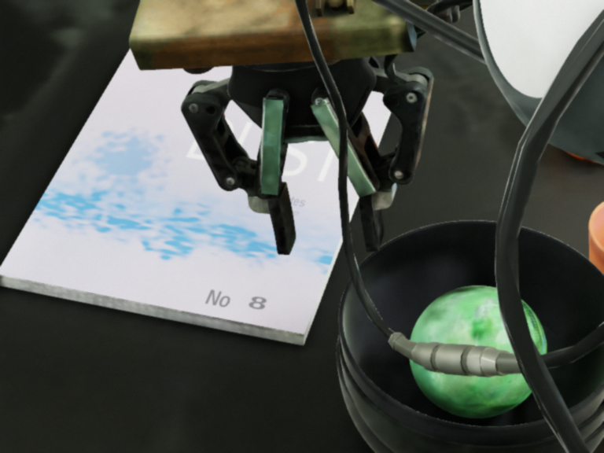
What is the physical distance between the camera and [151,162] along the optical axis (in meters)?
1.30

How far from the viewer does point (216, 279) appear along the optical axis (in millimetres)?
1202

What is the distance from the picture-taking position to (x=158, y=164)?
1297 mm

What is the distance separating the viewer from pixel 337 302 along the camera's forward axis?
1.20 metres

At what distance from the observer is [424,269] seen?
3.663ft

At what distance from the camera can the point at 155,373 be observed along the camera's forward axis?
114.9cm

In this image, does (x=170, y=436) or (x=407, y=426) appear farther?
(x=170, y=436)

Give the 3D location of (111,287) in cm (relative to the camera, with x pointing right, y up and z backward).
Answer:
(-12.6, -4.0, -119.4)

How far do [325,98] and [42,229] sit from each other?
34.0cm

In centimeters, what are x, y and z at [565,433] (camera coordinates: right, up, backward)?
(6.4, -5.0, -43.6)

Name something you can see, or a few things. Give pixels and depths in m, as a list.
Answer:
- black bowl [370, 440]: 1.049 m

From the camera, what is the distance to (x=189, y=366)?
1.15 meters

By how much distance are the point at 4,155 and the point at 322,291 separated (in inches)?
10.83

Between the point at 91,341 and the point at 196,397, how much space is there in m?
0.09

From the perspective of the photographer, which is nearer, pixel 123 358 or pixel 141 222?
pixel 123 358

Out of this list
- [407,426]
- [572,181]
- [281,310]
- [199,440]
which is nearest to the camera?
[407,426]

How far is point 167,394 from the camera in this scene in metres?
1.13

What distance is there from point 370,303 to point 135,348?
14.39 inches
